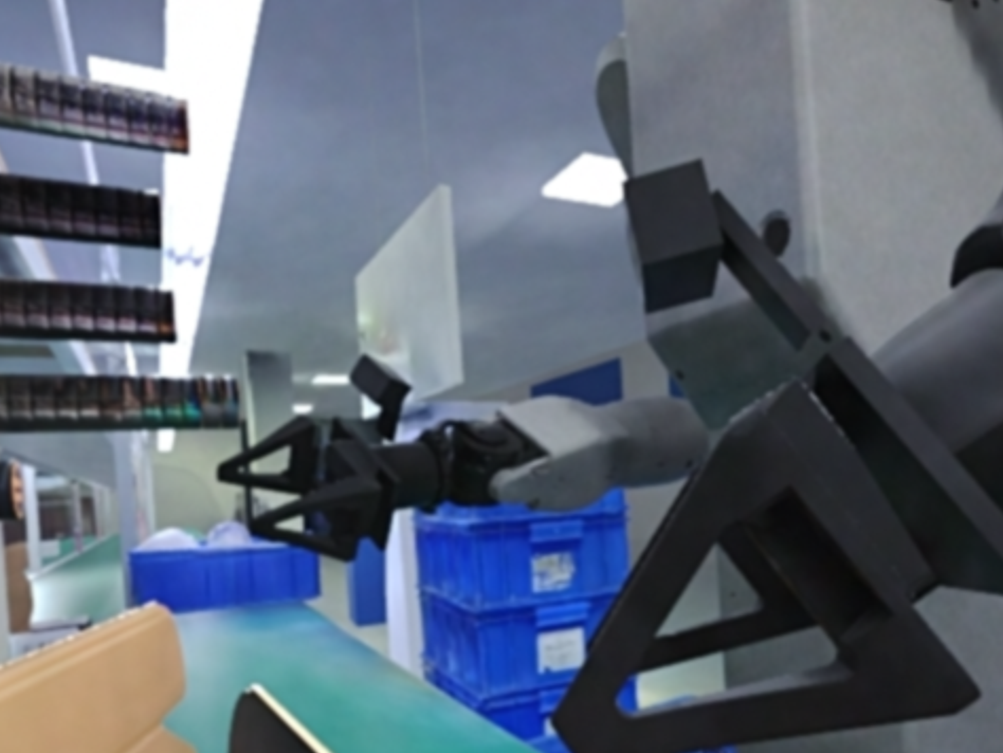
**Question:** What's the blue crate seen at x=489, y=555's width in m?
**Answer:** 0.17

